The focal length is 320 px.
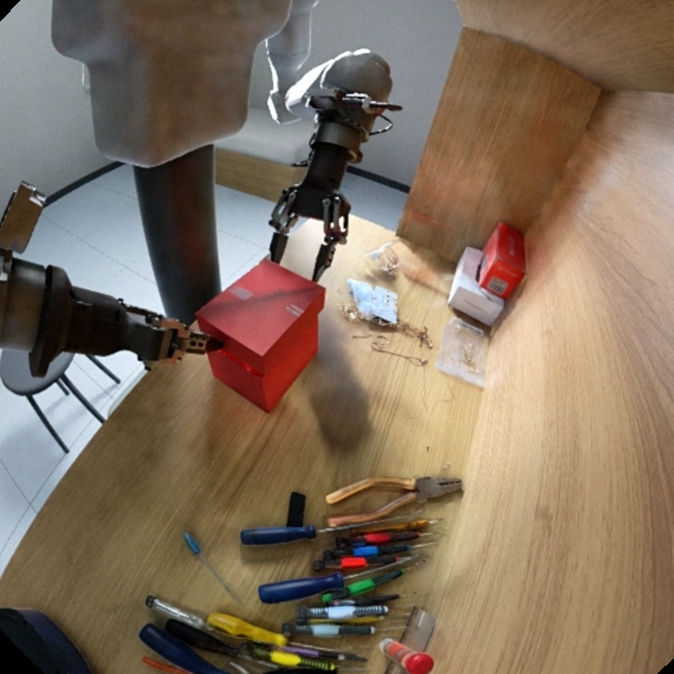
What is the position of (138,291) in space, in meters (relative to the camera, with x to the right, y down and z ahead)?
(-1.046, -0.229, 1.453)

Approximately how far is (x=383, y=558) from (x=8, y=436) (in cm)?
156.7

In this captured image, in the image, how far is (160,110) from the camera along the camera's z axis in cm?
24.9

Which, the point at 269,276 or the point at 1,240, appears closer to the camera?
the point at 1,240

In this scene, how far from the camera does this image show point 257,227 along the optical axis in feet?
6.463

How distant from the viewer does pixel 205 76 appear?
0.878ft

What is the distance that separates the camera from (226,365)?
36.9cm

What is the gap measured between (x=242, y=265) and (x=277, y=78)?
126.2cm

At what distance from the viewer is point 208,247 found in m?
0.489

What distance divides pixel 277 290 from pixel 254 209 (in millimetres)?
2011

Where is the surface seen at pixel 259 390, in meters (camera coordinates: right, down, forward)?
(-0.091, 0.063, 0.363)

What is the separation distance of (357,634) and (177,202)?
0.577m

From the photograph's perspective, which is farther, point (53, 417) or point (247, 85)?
point (53, 417)

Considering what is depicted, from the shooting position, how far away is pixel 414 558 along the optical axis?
0.294 metres

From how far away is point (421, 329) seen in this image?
0.536 m

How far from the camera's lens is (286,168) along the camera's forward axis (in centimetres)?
198.7

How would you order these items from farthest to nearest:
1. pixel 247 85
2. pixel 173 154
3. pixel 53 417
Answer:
pixel 53 417, pixel 247 85, pixel 173 154
